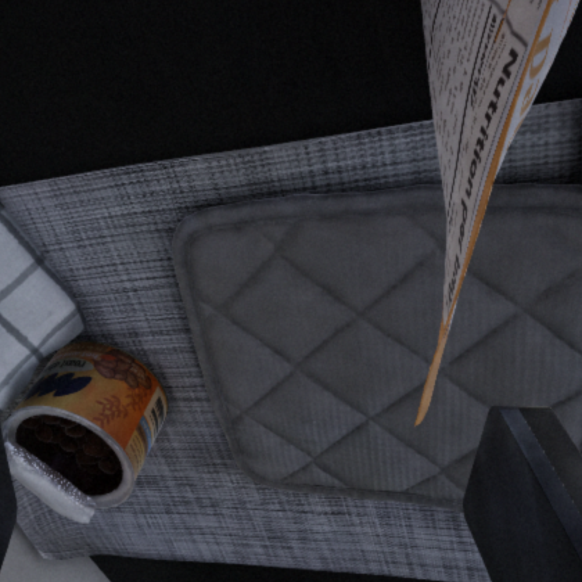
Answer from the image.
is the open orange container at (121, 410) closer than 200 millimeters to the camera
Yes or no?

no

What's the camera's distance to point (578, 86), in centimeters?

around 27.9 centimeters

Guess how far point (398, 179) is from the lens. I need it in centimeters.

around 31.2 centimeters

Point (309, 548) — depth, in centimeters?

around 48.9 centimeters

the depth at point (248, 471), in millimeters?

around 440 millimeters

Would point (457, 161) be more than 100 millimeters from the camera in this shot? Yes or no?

yes

